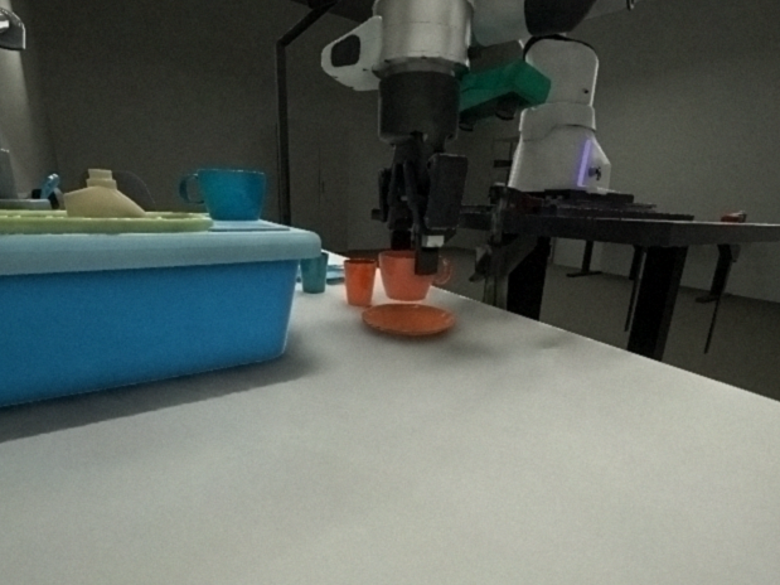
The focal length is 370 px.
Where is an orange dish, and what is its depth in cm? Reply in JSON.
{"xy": [391, 323], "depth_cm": 38.2}
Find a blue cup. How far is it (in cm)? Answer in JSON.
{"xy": [229, 194], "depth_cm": 32.4}
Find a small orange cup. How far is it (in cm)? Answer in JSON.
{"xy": [363, 276], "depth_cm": 44.1}
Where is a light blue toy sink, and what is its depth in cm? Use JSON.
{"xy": [114, 256], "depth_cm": 20.6}
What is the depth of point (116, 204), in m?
0.267
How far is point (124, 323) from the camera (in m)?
0.229
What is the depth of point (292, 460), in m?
0.182
